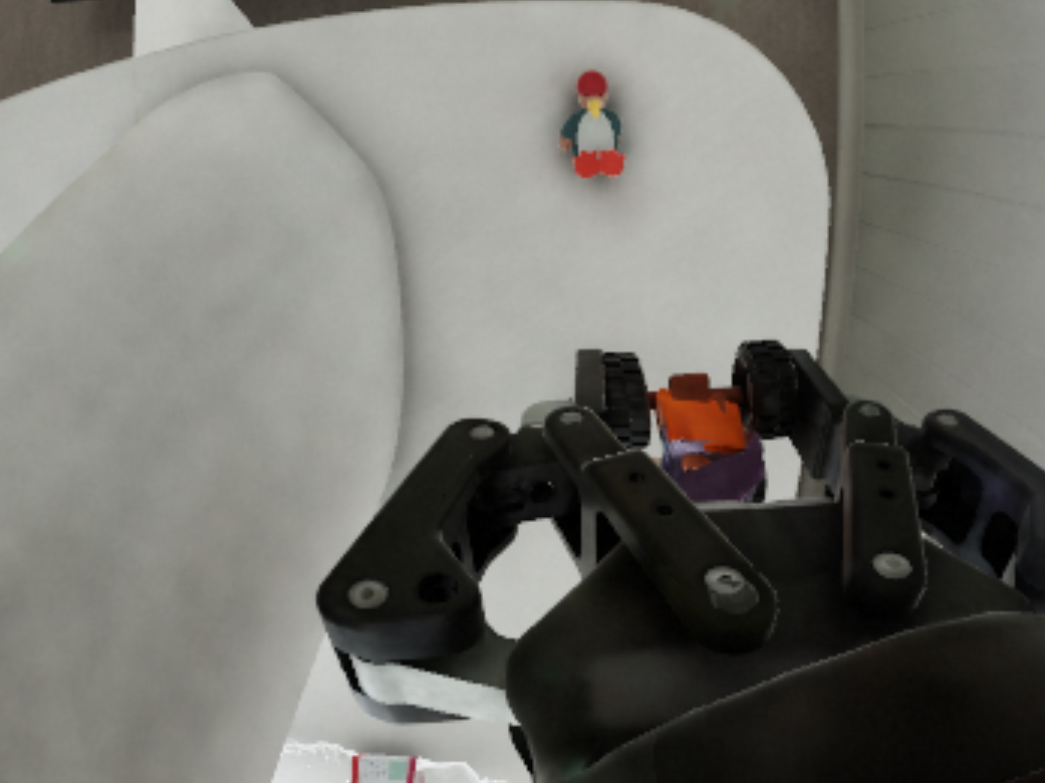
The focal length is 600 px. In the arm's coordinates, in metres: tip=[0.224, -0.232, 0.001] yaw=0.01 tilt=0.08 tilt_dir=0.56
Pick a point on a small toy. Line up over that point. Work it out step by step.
Small toy: pixel (588, 124)
Going straight down, the gripper lands at: (652, 319)
Error right in the image ≈ -0.026 m
Error up in the image ≈ 0.072 m
Image right, in the arm's axes = (cos(yaw), sin(yaw)) = (cos(0.01), sin(0.01)) = (1.000, 0.010)
Image up, in the arm's axes = (-sin(yaw), cos(yaw)) = (-0.010, 1.000)
Move = error right * image right + error up * image up = -0.026 * (1.000, 0.010) + 0.072 * (-0.010, 1.000) = (-0.027, 0.072) m
New position = tip + move = (0.224, -0.232) + (-0.027, 0.072) = (0.197, -0.160) m
Length of the move = sqrt((-0.027)^2 + 0.072^2) = 0.077 m
Already lined up (within 0.02 m)? 0.077 >= 0.02, so no
